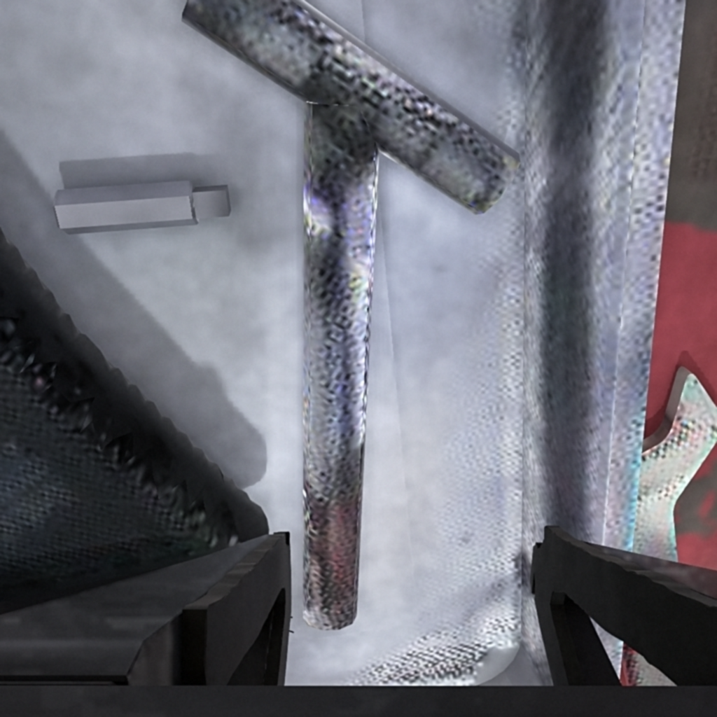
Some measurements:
gripper centering move for the surface at 335,340 ... Left by 16 mm / up by 31 mm
gripper line to the grey hexagonal bar, vertical (wrist cam) ... Up by 66 mm
gripper move toward the surface at 260,46 ... Left by 31 mm / up by 99 mm / forward by 40 mm
jaws-to-surface at 206,362 translation ... Left by 53 mm / up by 21 mm / forward by 70 mm
the grey hexagonal bar sideways distance from gripper ... Left by 57 mm
fingertip plane to the grey hexagonal bar ... 50 mm
the surface at 335,340 depth ... 180 mm
